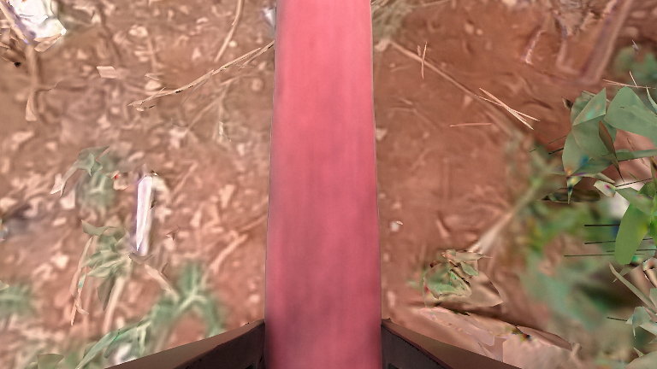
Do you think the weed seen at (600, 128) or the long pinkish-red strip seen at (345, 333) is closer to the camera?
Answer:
The long pinkish-red strip.
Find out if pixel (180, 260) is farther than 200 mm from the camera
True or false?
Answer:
False.
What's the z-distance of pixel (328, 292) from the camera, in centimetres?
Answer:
6.2 cm.
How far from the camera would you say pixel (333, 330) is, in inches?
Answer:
2.4 in.
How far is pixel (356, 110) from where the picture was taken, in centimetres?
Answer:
7.2 cm.
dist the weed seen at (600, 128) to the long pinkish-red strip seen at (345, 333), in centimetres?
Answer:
17.1 cm.
